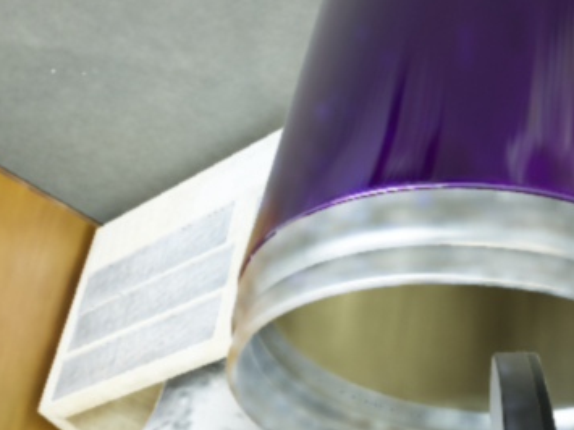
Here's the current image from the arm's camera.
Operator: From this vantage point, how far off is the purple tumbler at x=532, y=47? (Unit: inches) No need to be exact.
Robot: Somewhere near 7 in.
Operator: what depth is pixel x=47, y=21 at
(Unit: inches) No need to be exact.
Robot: 14 in or so.
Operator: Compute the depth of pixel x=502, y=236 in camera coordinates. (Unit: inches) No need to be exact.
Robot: It's roughly 6 in from the lens.
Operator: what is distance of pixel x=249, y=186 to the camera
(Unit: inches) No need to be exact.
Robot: It's about 14 in away.
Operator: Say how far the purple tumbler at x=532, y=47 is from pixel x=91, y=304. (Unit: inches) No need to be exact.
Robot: They're about 11 in apart.
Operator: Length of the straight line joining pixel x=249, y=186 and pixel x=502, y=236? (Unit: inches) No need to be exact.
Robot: They're about 9 in apart.
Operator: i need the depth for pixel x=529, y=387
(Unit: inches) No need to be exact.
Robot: Its depth is about 6 in.
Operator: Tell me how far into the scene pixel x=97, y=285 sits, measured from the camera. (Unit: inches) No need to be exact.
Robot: Pixel x=97, y=285 sits about 16 in away.
